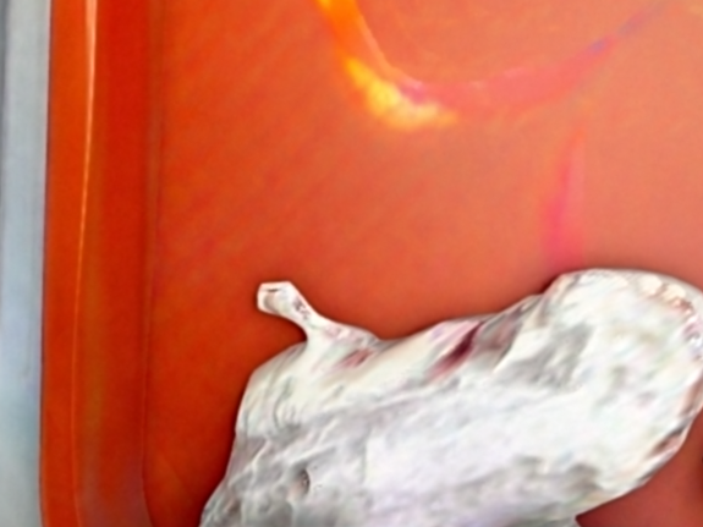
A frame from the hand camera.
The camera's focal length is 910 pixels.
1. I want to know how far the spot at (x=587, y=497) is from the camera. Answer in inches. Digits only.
8
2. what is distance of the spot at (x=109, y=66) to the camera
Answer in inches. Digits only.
8
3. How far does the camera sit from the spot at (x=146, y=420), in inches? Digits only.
8
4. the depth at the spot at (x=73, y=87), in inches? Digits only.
8
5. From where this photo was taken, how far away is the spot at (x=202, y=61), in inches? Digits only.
8
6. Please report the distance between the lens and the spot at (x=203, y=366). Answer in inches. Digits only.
8
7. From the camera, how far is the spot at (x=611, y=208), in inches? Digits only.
8
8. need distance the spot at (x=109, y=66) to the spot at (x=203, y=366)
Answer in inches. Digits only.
3
